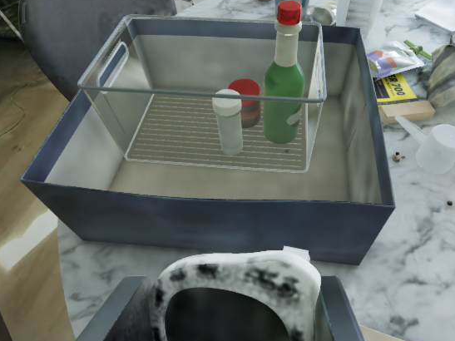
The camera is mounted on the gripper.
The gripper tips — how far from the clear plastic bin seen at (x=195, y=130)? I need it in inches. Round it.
~11 inches.
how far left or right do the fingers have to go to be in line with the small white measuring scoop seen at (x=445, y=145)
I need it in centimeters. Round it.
Right: 23 centimeters.
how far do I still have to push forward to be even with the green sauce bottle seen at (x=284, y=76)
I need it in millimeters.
~280 millimeters.
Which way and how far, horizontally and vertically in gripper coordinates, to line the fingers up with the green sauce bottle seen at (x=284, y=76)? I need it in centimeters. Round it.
Right: 3 centimeters, then up: 7 centimeters.
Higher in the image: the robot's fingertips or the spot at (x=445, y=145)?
The spot at (x=445, y=145).
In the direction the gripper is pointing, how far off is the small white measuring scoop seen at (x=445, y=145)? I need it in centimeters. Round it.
~29 centimeters.
